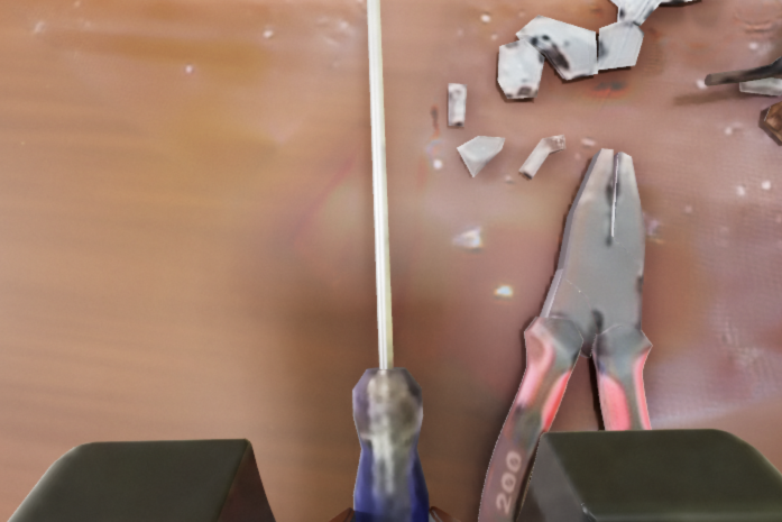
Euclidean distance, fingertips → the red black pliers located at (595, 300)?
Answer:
11.0 cm
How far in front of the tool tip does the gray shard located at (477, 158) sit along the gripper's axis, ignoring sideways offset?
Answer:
10.1 cm
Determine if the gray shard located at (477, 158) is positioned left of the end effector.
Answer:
No
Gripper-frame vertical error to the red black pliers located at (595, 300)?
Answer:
Up 4.2 cm
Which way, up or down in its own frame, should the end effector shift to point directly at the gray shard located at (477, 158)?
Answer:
Up
